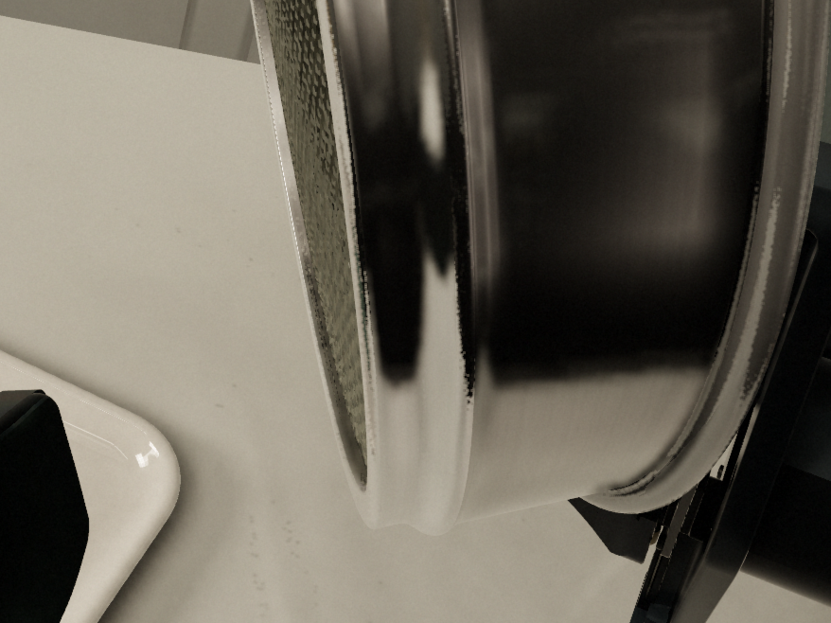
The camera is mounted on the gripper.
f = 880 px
1. how much distance between gripper fingers and the surface at (277, 125)
[A] 7.1 inches
[B] 3.3 inches
[C] 1.6 inches
A
